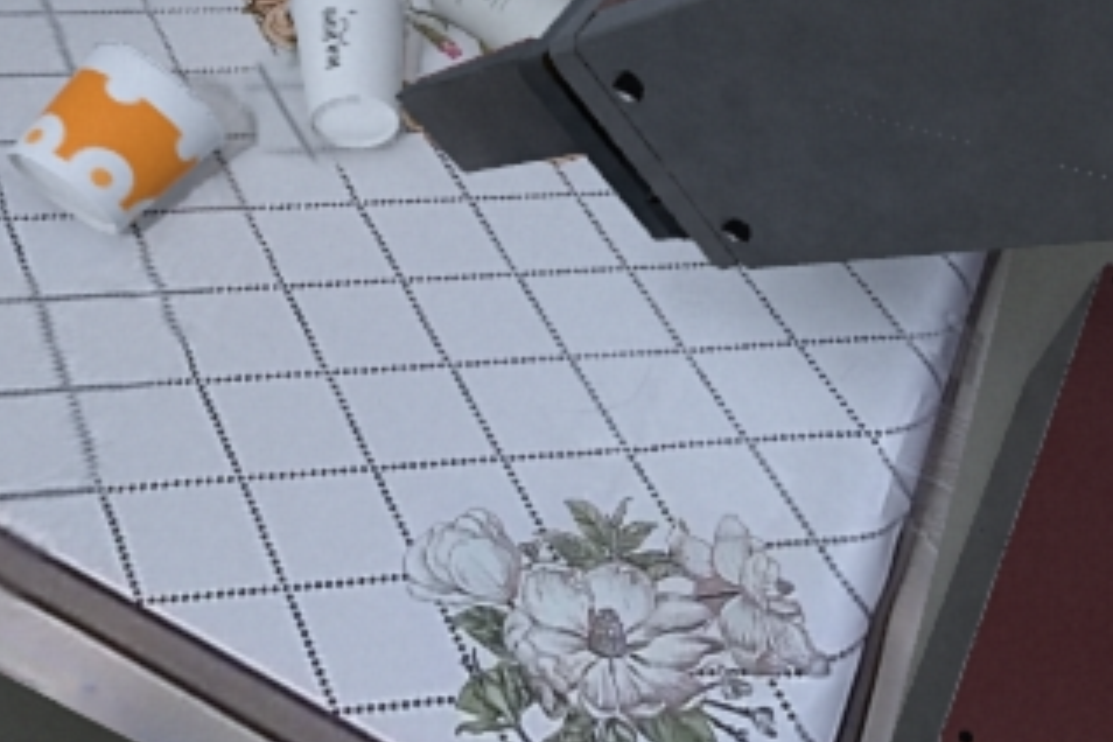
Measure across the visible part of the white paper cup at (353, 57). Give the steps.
True span ≈ 5.7 cm
Edge pixels: (301, 57), (402, 57)
Apparent span = 402 - 301 = 101 px
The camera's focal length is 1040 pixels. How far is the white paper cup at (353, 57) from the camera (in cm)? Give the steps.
Distance from the camera = focal length · true span / apparent span = 1040 · 5.7 / 101 = 58.7 cm
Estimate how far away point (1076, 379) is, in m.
1.07
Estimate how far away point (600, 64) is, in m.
0.14
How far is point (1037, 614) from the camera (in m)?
0.93
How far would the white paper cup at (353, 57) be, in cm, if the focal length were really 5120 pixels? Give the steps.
Distance from the camera = focal length · true span / apparent span = 5120 · 5.7 / 101 = 289.0 cm
